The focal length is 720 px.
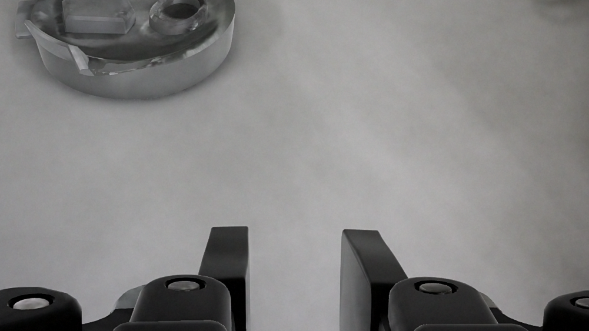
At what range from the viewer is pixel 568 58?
1.029 ft

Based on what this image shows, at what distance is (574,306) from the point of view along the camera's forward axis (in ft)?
0.291

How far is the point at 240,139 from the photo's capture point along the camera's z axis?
0.270 meters

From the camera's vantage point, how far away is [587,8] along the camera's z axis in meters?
0.343

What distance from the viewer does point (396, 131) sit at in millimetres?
276

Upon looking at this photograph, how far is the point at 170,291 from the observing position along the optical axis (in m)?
0.091

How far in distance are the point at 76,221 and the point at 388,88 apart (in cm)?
13.4

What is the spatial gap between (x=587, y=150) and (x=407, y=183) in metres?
0.072

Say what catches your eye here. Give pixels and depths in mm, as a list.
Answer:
- grey flask lid (127,47): 287 mm

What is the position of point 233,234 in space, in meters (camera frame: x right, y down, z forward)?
(-0.011, 0.013, 0.131)

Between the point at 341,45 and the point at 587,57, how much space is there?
106 millimetres

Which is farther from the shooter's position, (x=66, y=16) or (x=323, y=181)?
(x=66, y=16)

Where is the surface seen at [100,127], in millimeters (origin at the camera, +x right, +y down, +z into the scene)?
(-74, -15, 272)

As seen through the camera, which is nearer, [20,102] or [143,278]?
[143,278]

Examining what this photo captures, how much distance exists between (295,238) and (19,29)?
0.149m

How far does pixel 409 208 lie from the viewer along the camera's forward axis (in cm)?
24.8

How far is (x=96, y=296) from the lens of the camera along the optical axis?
218 mm

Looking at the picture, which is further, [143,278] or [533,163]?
[533,163]
